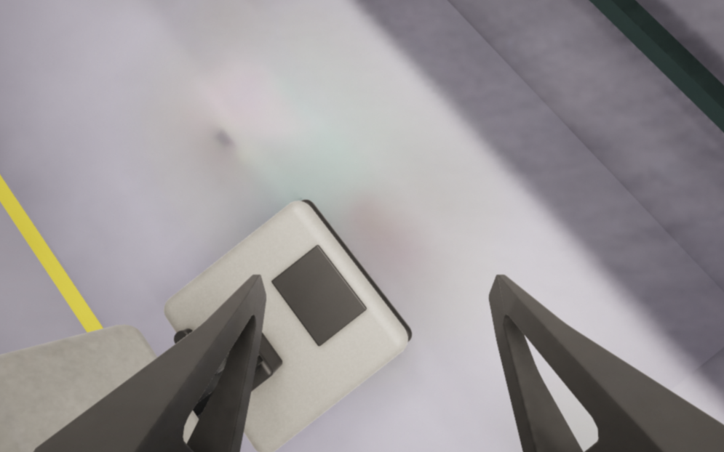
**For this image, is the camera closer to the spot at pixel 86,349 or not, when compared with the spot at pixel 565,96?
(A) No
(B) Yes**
B

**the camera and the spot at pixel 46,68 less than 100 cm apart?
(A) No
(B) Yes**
A

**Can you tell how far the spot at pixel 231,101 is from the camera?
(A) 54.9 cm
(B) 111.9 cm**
B

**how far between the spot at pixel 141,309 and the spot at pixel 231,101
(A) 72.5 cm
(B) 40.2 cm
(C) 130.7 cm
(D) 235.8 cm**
A

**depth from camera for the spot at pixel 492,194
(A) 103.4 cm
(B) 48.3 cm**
A

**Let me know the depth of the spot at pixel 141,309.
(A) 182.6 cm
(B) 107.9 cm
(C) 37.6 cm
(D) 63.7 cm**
B

